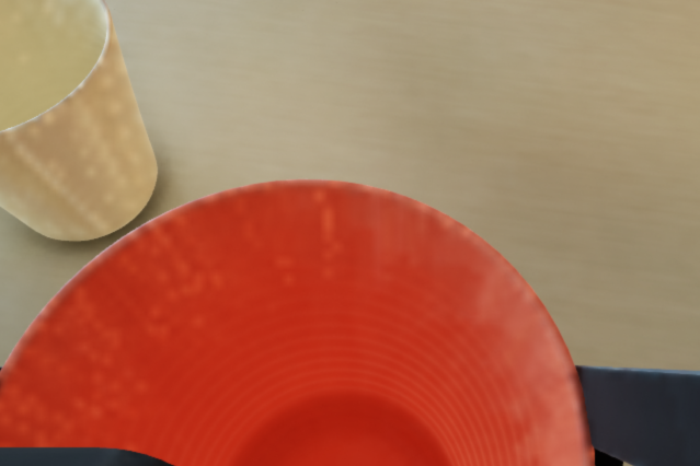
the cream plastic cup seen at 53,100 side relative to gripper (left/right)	left
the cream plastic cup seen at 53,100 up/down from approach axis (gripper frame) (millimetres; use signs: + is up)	46
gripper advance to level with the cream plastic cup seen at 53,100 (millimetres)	185
